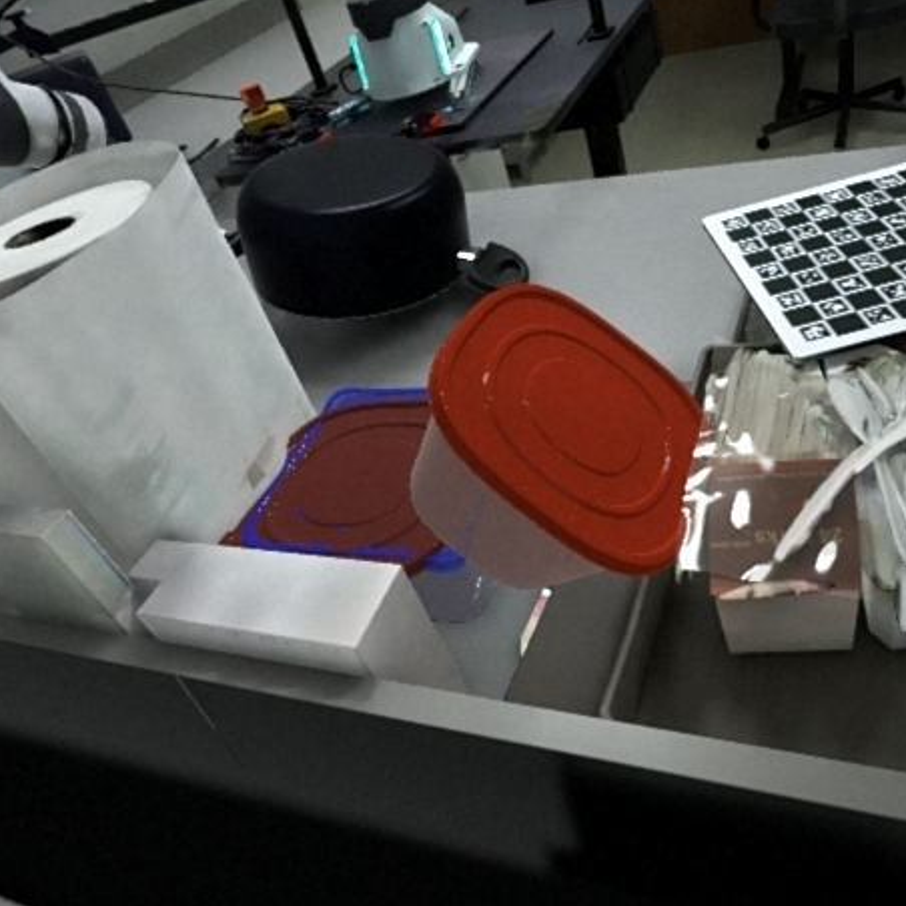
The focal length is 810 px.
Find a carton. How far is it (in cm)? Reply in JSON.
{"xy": [71, 588], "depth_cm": 43.4}
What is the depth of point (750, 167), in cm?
94.1
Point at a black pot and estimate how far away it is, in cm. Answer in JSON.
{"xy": [323, 249], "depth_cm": 76.3}
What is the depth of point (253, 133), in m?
1.314
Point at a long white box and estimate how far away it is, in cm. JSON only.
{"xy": [277, 604], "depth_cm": 40.9}
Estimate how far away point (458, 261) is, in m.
0.848
